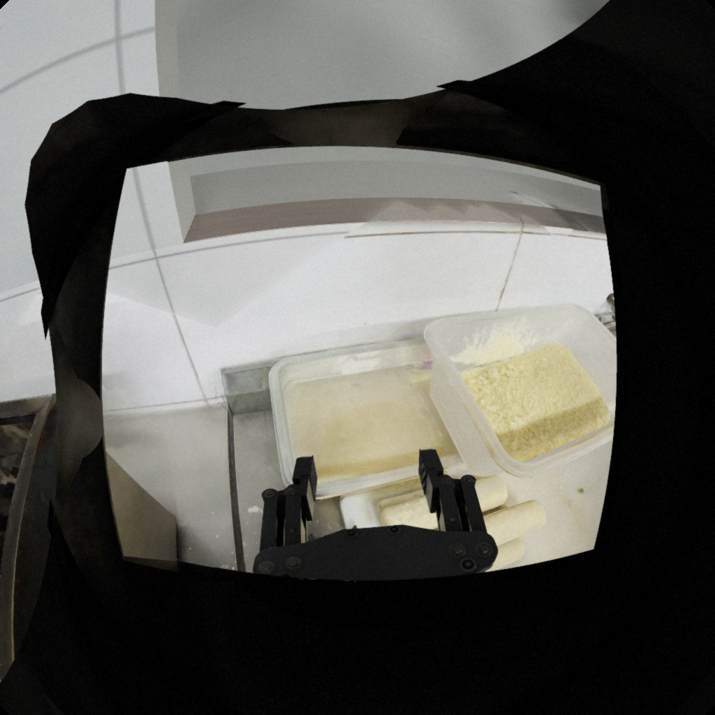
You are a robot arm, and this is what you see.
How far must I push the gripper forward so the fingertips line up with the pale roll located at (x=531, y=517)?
5.0in
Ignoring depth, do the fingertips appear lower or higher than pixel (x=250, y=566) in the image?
higher
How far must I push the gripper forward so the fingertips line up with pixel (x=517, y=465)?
3.8in
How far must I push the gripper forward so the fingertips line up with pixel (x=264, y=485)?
10.5in
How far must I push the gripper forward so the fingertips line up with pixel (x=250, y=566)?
5.4in
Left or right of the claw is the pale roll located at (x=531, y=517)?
right
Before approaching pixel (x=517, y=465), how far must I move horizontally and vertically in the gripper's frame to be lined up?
right by 6.3in, down by 4.0in
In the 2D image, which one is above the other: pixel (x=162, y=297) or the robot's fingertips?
pixel (x=162, y=297)
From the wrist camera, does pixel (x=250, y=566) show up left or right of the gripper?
left
